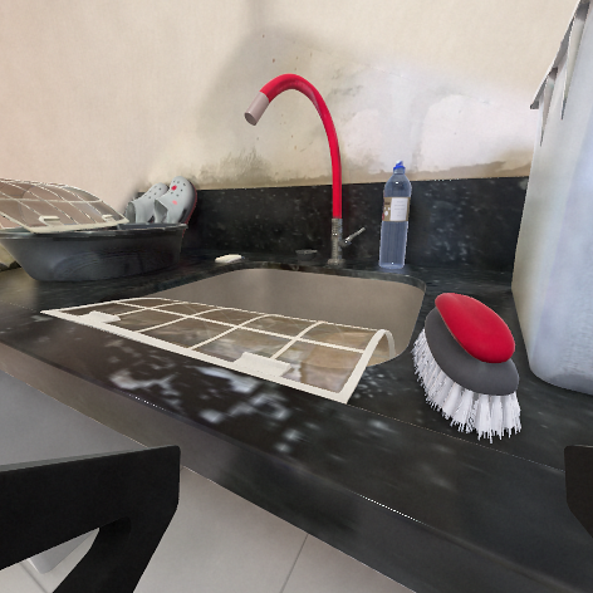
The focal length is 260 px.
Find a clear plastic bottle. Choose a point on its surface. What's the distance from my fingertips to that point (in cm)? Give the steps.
Where the fingertips would meet: pixel (372, 474), depth ≈ 6.0 cm
Clear plastic bottle: pixel (390, 238), depth ≈ 57.6 cm
Ahead = object depth - fingertip depth = 57.6 - 6.0 = 51.6 cm
Right of the fingertips ≈ 12.1 cm
Down from the fingertips ≈ -18.2 cm
Distance = √(ahead² + right² + down²) = √(51.6² + 12.1² + (-18.2)²) = 56.0 cm
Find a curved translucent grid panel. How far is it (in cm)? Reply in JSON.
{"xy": [42, 200], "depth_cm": 53.1}
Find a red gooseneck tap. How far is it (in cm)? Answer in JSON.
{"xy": [337, 235], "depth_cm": 63.4}
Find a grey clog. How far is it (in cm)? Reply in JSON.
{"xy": [185, 195], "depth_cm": 81.9}
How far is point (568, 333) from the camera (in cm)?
18.5
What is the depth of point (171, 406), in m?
0.155
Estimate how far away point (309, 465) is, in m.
0.119
